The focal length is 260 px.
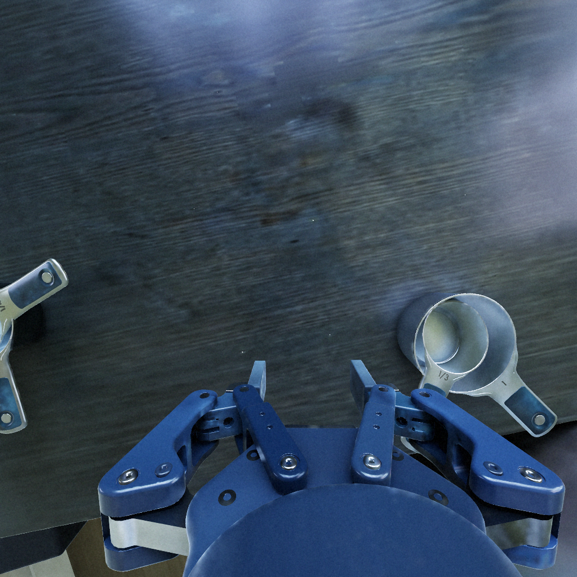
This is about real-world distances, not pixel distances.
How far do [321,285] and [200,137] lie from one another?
182mm

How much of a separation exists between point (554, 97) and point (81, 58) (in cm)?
44.3

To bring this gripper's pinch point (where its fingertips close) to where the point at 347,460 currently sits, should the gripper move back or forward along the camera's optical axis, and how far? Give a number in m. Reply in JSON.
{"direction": "back", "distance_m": 0.094}

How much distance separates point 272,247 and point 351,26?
0.213 m

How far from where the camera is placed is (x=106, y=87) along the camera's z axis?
24.1 centimetres

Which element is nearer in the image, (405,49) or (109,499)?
(109,499)

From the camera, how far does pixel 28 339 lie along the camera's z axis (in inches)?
9.86

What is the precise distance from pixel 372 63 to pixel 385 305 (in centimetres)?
22.7

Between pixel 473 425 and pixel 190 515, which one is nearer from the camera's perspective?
pixel 190 515

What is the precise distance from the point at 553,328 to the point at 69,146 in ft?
1.672

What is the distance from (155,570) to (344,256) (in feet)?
5.476

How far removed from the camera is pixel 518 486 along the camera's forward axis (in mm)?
76

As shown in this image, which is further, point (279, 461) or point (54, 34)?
point (54, 34)

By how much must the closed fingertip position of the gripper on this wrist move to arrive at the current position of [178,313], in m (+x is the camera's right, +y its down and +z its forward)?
(-0.124, -0.034, 0.078)

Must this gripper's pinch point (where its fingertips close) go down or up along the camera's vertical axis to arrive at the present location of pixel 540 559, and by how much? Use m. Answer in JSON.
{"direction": "down", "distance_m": 0.022}

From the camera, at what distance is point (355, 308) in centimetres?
26.1

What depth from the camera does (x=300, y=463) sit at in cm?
8.0

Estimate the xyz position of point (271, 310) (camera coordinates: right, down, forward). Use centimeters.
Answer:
(-1.7, 2.2, 26.1)

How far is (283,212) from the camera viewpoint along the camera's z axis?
0.252m

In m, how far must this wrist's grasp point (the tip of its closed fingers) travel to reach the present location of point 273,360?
0.089

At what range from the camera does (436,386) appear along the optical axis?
219 millimetres

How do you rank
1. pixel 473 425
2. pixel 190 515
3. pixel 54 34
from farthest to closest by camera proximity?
pixel 54 34 → pixel 473 425 → pixel 190 515

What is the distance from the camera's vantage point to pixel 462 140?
0.247m

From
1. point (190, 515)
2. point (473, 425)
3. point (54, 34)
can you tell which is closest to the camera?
point (190, 515)

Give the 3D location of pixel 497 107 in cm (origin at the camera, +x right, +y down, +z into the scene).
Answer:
(19.8, -17.1, 24.4)

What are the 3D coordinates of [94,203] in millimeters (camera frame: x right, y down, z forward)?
(-187, -82, 250)

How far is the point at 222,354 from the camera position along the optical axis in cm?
26.5
